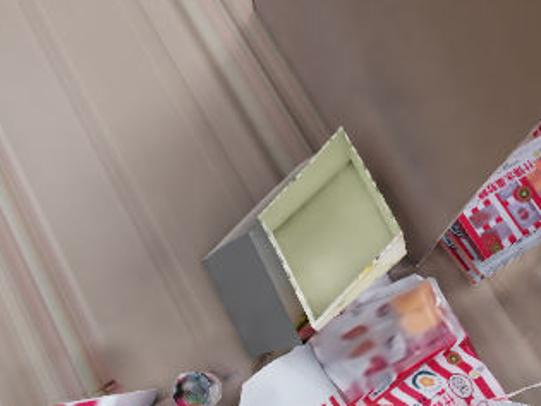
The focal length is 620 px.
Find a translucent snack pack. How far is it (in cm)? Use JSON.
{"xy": [383, 338], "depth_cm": 102.6}
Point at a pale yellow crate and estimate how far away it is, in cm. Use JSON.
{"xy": [328, 248], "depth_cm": 95.6}
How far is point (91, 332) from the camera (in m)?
1.10
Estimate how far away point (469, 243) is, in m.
1.03
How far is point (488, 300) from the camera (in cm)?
108.8
